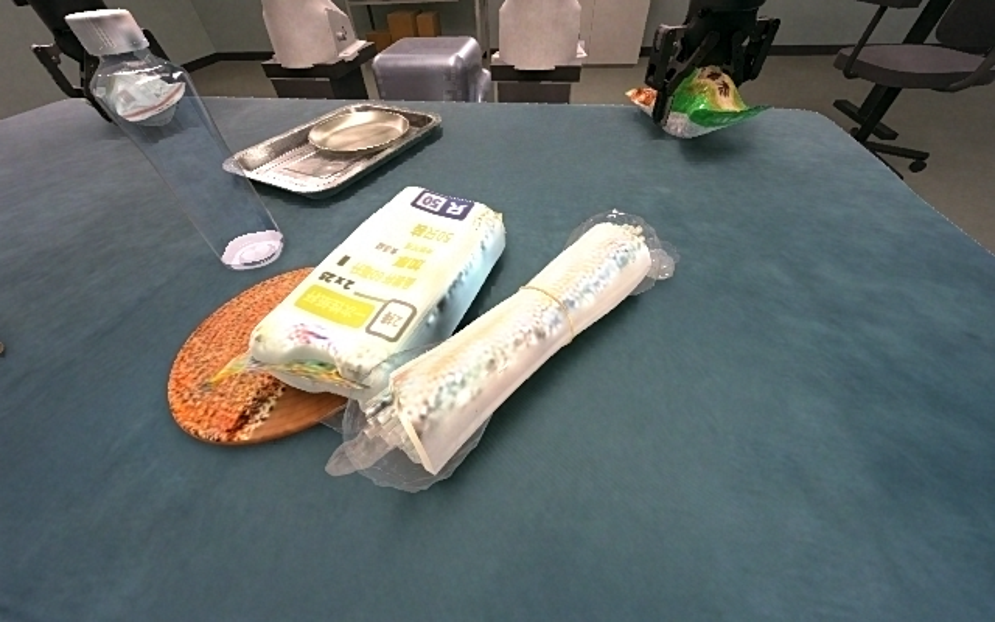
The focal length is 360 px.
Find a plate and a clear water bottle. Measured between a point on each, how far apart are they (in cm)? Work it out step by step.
Plate: pixel (359, 132), depth ≈ 52.3 cm
Clear water bottle: pixel (218, 195), depth ≈ 26.9 cm
Difference in the image plane ≈ 17.4 cm
Depth difference = 52.3 - 26.9 = 25.4 cm
Straight-line distance = sqrt(difference in the image plane^2 + depth difference^2) = sqrt(17.4^2 + 25.4^2) = 30.8 cm
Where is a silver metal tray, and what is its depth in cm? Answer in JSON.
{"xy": [274, 159], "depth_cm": 47.3}
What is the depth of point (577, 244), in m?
0.248
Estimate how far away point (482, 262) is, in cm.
26.2
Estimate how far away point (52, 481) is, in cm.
19.9
